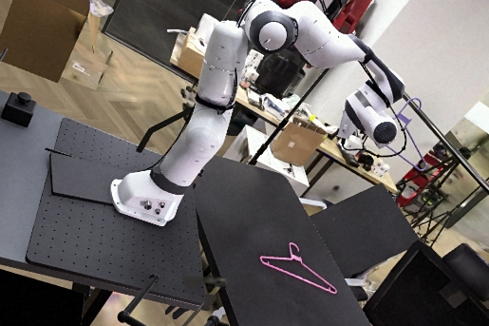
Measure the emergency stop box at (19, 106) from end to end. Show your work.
Real span ≈ 9.6 cm
Edge pixels: (14, 122), (25, 93)
Span in pixels = sqrt((25 - 14)^2 + (122 - 93)^2) = 31 px
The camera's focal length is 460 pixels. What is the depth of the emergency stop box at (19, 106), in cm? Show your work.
Distance = focal length * real span / span in pixels = 460 * 9.6 / 31 = 142.5 cm
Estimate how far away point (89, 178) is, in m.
1.404
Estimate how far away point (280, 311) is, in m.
1.635
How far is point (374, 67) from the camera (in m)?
1.293
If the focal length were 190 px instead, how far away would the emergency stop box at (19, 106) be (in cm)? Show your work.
Distance = focal length * real span / span in pixels = 190 * 9.6 / 31 = 58.8 cm
